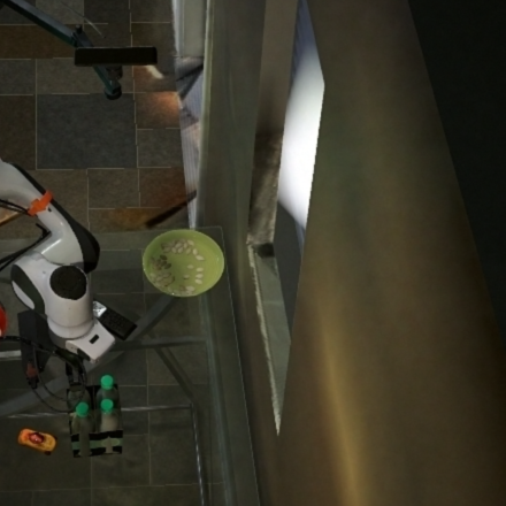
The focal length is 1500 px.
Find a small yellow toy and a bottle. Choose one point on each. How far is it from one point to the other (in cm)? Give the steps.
Small yellow toy: pixel (43, 441), depth: about 313.4 cm
Bottle: pixel (87, 423), depth: about 304.9 cm
Difference in the image plane: about 11.1 cm
Depth difference = 313.4 - 304.9 = 8.5 cm
Straight-line distance = sqrt(difference in the image plane^2 + depth difference^2) = sqrt(11.1^2 + 8.5^2) = 14.0 cm
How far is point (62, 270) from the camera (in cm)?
278.0
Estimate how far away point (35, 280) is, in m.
2.810
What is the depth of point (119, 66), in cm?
317.4
